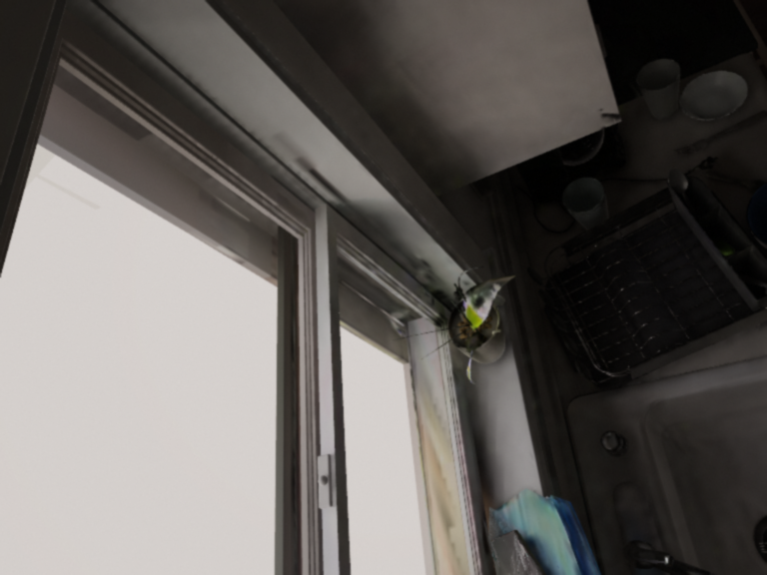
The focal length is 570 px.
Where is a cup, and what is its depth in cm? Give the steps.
Location: (665, 71)
Opposite edges: (658, 59), (658, 118)
Apparent size = 118 - 59 = 59 px
Physical size ~ 13.7 cm
Distance from the camera = focal length * physical size / apparent size = 570 * 13.7 / 59 = 132.4 cm
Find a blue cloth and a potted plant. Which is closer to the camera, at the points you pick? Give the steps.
Blue cloth: at (551, 549), depth ~ 90.9 cm
Potted plant: at (484, 338), depth ~ 100.3 cm
Compare the depths: 90.9 < 100.3
Answer: blue cloth
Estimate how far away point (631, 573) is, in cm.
105.8
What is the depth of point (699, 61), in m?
1.389
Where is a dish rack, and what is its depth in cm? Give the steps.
Location: (600, 319)
Opposite edges: (606, 219), (680, 358)
Apparent size = sqrt((680 - 606)**2 + (358 - 219)**2) = 157 px
Physical size ~ 33.5 cm
Distance from the camera = focal length * physical size / apparent size = 570 * 33.5 / 157 = 121.6 cm
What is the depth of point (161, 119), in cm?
59.7
